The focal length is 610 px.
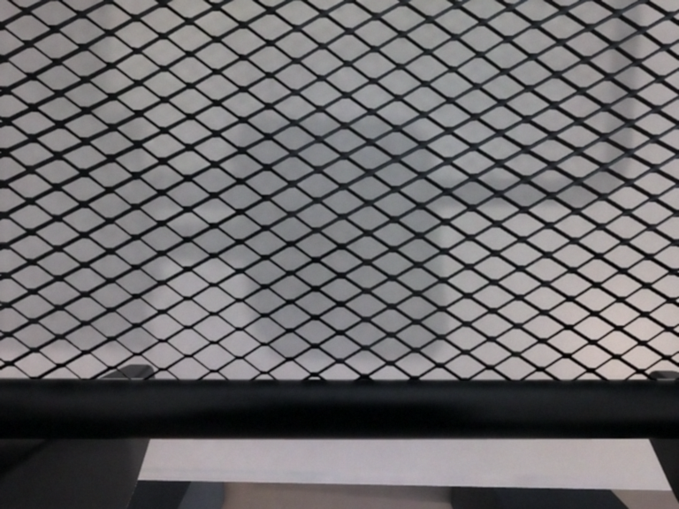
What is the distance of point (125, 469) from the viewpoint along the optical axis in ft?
0.309

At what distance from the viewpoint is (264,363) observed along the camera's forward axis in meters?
0.177

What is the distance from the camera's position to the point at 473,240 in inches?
2.83

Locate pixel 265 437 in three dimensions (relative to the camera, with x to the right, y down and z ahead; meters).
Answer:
(-0.009, 0.021, 0.071)

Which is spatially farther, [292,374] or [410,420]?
[292,374]

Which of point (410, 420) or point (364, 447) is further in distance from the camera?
point (364, 447)

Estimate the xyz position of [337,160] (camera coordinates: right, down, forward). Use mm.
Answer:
(0, -11, 71)

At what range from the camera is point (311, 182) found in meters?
0.172

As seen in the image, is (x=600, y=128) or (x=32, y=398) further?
(x=600, y=128)

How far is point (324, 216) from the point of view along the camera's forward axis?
0.173 meters

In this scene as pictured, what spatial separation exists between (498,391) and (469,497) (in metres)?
0.850

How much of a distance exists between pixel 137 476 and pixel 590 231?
3.09 inches

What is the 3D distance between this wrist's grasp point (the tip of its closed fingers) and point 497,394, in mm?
39

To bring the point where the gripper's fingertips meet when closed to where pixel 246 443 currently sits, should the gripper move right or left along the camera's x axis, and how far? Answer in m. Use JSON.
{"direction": "left", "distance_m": 0.038}

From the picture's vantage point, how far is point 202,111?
71mm

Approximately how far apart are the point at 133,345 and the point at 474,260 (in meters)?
0.101

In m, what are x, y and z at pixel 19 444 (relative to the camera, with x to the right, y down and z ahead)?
(-0.039, 0.023, 0.074)

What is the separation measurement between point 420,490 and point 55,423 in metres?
0.979

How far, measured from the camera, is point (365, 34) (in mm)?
169

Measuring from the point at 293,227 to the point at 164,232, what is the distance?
37 millimetres

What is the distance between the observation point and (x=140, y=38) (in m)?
0.168

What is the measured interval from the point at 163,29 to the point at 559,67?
0.363ft

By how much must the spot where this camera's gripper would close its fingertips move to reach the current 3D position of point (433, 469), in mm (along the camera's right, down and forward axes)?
(17, 39, 72)

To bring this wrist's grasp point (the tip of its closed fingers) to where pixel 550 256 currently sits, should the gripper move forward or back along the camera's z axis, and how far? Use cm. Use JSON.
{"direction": "back", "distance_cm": 3.6}

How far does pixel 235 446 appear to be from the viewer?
179mm
